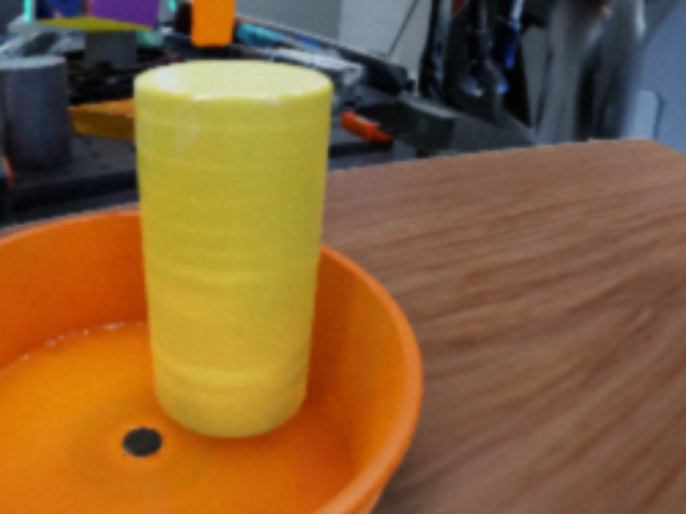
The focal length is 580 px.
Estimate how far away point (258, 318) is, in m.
0.088
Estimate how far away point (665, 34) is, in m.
0.540
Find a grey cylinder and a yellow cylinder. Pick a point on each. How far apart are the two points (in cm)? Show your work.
Grey cylinder: pixel (39, 118), depth ≈ 29.9 cm
Yellow cylinder: pixel (225, 217), depth ≈ 7.8 cm
Offset in the image plane ≈ 14.6 cm
Depth offset = 29.9 - 7.8 = 22.1 cm
Straight-line distance = √(offset in the image plane² + depth offset²) = √(14.6² + 22.1²) = 26.5 cm
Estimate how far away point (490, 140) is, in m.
0.461
